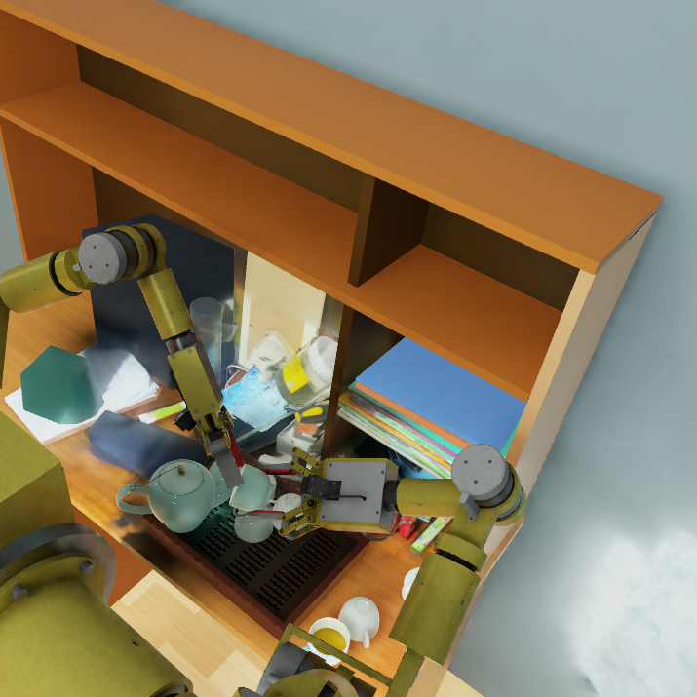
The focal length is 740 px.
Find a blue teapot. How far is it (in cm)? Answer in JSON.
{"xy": [199, 501], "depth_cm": 116.7}
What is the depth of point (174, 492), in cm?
115.9
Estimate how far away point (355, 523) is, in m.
0.96
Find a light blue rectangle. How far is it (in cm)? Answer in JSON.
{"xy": [266, 411], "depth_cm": 142.5}
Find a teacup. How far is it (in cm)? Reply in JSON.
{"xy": [258, 481], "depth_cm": 104.4}
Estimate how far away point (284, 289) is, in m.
1.44
